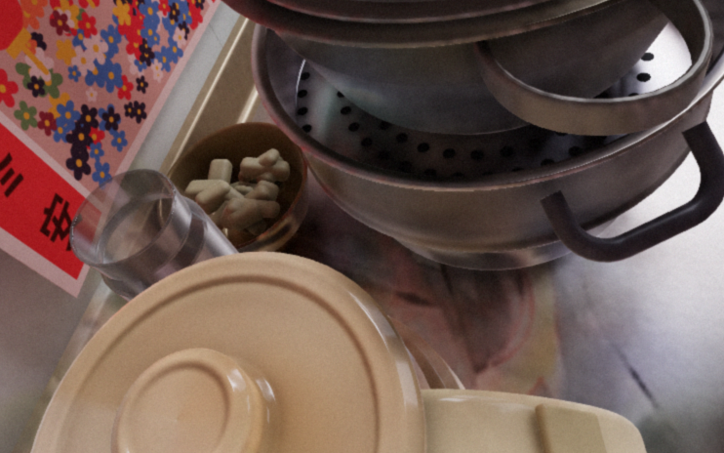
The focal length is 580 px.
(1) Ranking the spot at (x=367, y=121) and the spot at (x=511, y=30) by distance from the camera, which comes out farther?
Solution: spot at (x=367, y=121)
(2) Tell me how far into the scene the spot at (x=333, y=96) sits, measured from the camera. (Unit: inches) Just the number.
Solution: 15.2
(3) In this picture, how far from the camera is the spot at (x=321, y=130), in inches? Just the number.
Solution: 14.6
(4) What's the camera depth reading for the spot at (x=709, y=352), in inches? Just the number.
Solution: 13.7
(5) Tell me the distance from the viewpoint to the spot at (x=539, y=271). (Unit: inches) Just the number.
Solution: 15.8
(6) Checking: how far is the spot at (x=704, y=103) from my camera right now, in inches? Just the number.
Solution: 11.5
